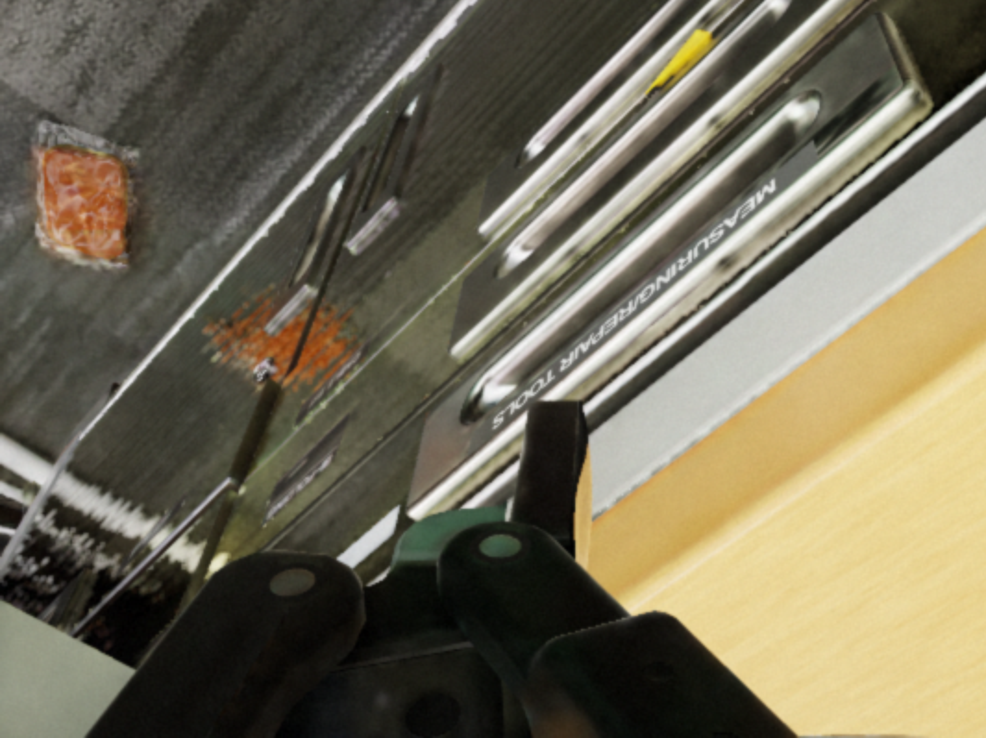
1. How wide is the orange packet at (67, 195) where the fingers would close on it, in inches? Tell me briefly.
The breadth of the orange packet at (67, 195) is about 4.1 inches.
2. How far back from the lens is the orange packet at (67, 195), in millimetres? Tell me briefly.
The camera is separated from the orange packet at (67, 195) by 1294 millimetres.
